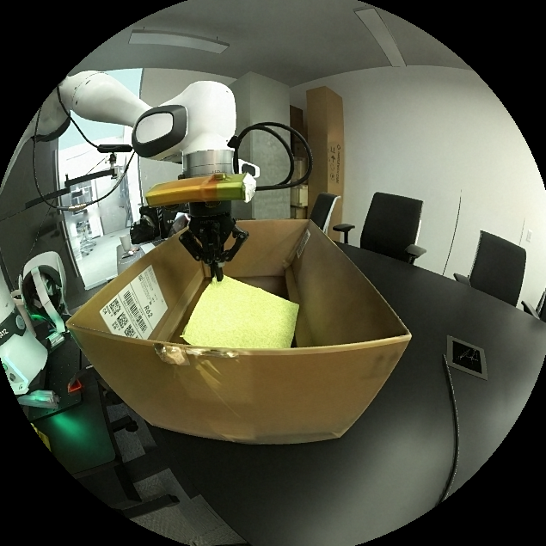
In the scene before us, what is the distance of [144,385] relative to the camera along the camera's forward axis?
160 millimetres

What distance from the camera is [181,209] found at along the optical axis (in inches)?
55.25

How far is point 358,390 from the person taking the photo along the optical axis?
159mm

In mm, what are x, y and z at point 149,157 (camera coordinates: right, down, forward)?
(-198, -185, 233)

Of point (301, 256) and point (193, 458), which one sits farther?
point (301, 256)

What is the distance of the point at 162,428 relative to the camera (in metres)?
0.243

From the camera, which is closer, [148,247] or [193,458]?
[193,458]

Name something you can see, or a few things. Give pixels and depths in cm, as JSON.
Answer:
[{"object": "vr headset", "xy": [52, 297], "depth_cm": 30.9}]

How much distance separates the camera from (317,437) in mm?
228

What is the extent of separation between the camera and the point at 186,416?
0.630 ft

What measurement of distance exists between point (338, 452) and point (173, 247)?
1.737 ft

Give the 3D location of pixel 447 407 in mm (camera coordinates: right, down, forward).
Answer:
(378, 291, 231)

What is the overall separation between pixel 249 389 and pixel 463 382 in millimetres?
534

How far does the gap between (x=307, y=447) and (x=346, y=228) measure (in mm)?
1371

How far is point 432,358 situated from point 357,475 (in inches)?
14.20

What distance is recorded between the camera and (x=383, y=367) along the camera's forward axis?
143 mm

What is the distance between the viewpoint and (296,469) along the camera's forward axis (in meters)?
0.198

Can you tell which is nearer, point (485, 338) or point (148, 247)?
point (485, 338)
